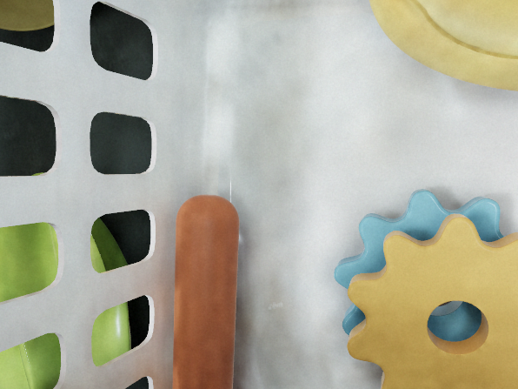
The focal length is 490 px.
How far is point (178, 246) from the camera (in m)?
0.143
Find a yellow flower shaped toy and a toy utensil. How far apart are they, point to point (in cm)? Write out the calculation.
Yellow flower shaped toy: at (419, 368), depth: about 12.2 cm
Toy utensil: at (215, 280), depth: about 14.0 cm
Gap in the image plane: about 5.5 cm
Depth gap = 14.0 - 12.2 = 1.8 cm
Total distance = sqrt(gap in the image plane^2 + depth gap^2) = sqrt(5.5^2 + 1.8^2) = 5.8 cm
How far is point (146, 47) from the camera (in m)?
0.162
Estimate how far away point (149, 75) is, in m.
0.163
